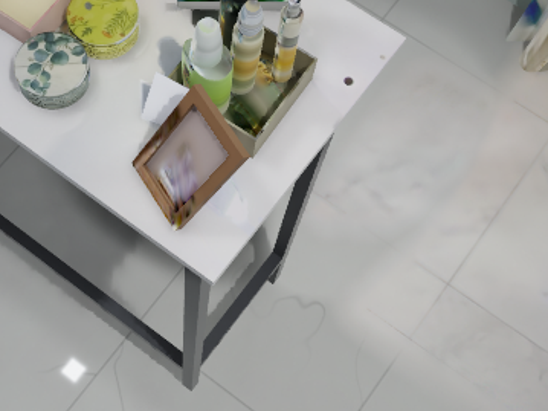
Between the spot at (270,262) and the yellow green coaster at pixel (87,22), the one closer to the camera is the yellow green coaster at pixel (87,22).
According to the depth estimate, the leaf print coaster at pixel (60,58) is 115cm from the camera.
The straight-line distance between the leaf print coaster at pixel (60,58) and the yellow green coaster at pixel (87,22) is 7cm.
